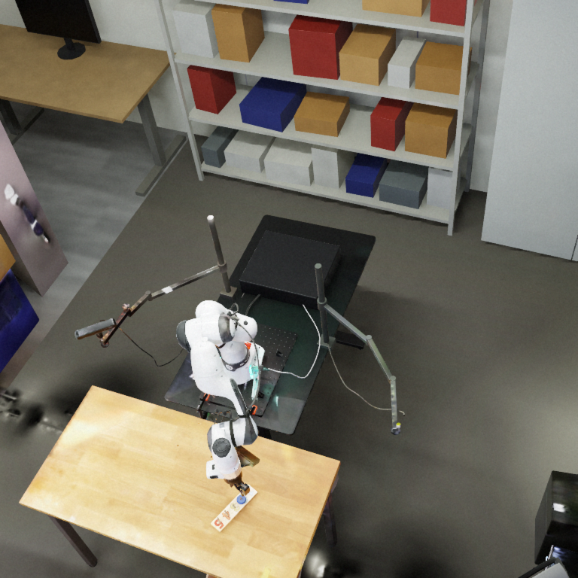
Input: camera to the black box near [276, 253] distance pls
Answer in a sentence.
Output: Looking through the camera, the black box near [276, 253] is about 3.82 meters away.
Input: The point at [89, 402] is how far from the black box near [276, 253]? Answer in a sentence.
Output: The real-world distance between the black box near [276, 253] and the point at [89, 402] is approximately 1.13 meters.
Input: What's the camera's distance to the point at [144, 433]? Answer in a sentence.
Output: The point at [144, 433] lies at roughly 3.36 meters from the camera.
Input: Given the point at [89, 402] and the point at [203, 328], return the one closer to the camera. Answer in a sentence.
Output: From the camera's viewpoint, the closer of the point at [89, 402] and the point at [203, 328] is the point at [203, 328].
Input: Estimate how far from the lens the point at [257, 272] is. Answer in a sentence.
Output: From the viewpoint of this photo, the point at [257, 272] is 3.75 meters away.
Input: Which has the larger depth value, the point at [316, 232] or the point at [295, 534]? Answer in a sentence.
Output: Comparing the point at [295, 534] and the point at [316, 232], the more distant object is the point at [316, 232].
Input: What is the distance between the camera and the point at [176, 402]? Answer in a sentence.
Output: The camera is separated from the point at [176, 402] by 3.44 meters.
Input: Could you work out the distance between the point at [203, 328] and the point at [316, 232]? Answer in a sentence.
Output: In the real scene, the point at [203, 328] and the point at [316, 232] are separated by 1.36 meters, point to point.
